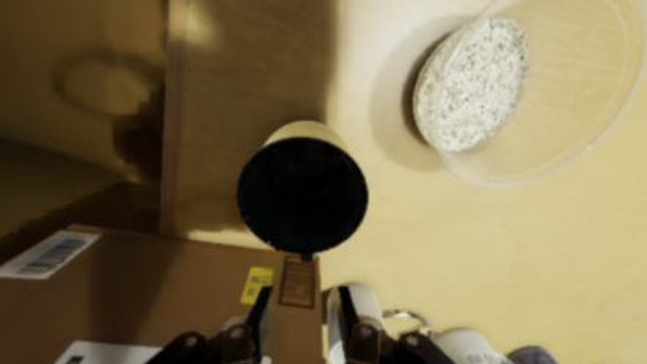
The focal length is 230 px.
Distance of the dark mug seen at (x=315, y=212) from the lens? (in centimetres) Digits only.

25.0

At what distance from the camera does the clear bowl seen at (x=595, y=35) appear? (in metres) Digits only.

0.178

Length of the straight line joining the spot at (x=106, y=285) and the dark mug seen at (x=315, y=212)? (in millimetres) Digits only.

216

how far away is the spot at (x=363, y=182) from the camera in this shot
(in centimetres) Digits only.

17.4

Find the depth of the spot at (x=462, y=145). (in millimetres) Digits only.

253

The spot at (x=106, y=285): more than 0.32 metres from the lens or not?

No

